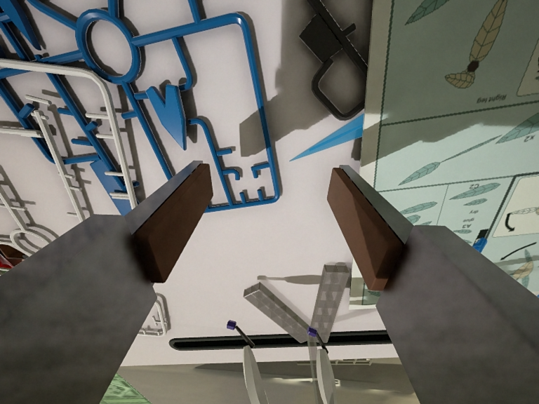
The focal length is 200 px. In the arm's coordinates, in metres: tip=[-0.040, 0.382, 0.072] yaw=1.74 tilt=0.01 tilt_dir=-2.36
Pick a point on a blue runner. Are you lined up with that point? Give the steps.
Blue runner: pixel (205, 24)
Going straight down, the gripper lands at: (271, 164)
Gap right in the picture ≈ -0.027 m
Gap up in the picture ≈ 0.055 m
Picture right, in the arm's axes = (cos(yaw), sin(yaw)) = (cos(1.74), sin(1.74)) = (-0.168, 0.986)
Picture up, in the arm's axes = (-sin(yaw), cos(yaw)) = (-0.986, -0.168)
Move = gap right × picture right + gap up × picture up = -0.027 × (-0.168, 0.986) + 0.055 × (-0.986, -0.168) = (-0.050, -0.036) m
Target = tip + move = (-0.040, 0.382) + (-0.050, -0.036) = (-0.090, 0.346) m
Length of the move = √((-0.050)² + (-0.036)²) = 0.062 m
Lined up (within 0.02 m)? 0.062 ≥ 0.02, so no
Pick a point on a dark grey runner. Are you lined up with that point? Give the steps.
Dark grey runner: pixel (316, 34)
Going straight down, the gripper lands at: (271, 164)
Gap right in the picture ≈ 0.016 m
Gap up in the picture ≈ 0.053 m
Picture right, in the arm's axes = (cos(yaw), sin(yaw)) = (cos(1.74), sin(1.74)) = (-0.168, 0.986)
Picture up, in the arm's axes = (-sin(yaw), cos(yaw)) = (-0.986, -0.168)
Move = gap right × picture right + gap up × picture up = 0.016 × (-0.168, 0.986) + 0.053 × (-0.986, -0.168) = (-0.055, 0.007) m
Target = tip + move = (-0.040, 0.382) + (-0.055, 0.007) = (-0.095, 0.389) m
Length of the move = √((-0.055)² + 0.007²) = 0.055 m
Lined up (within 0.02 m)? 0.055 ≥ 0.02, so no
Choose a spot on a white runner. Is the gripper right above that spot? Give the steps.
White runner: pixel (23, 64)
Going straight down, the gripper lands at: (271, 164)
Gap right in the picture ≈ -0.104 m
Gap up in the picture ≈ 0.040 m
Picture right, in the arm's axes = (cos(yaw), sin(yaw)) = (cos(1.74), sin(1.74)) = (-0.168, 0.986)
Picture up, in the arm's axes = (-sin(yaw), cos(yaw)) = (-0.986, -0.168)
Move = gap right × picture right + gap up × picture up = -0.104 × (-0.168, 0.986) + 0.040 × (-0.986, -0.168) = (-0.022, -0.109) m
Target = tip + move = (-0.040, 0.382) + (-0.022, -0.109) = (-0.062, 0.273) m
Length of the move = √((-0.022)² + (-0.109)²) = 0.111 m
Lined up (within 0.02 m)? 0.111 ≥ 0.02, so no
